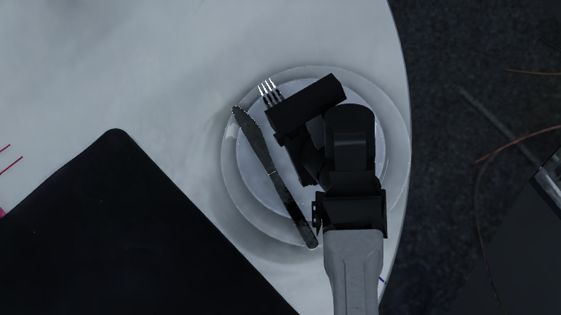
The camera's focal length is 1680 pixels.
camera-to-point at (279, 265) distance ... 2.11 m.
the point at (259, 105) depth estimate ... 2.14 m.
depth at the knife near (266, 158) ... 2.12 m.
the point at (117, 268) depth (from camera) ... 2.11 m.
the point at (202, 211) z distance from camera ... 2.13 m.
the point at (160, 77) z distance from camera ... 2.19 m.
the point at (248, 33) camera range ... 2.21 m.
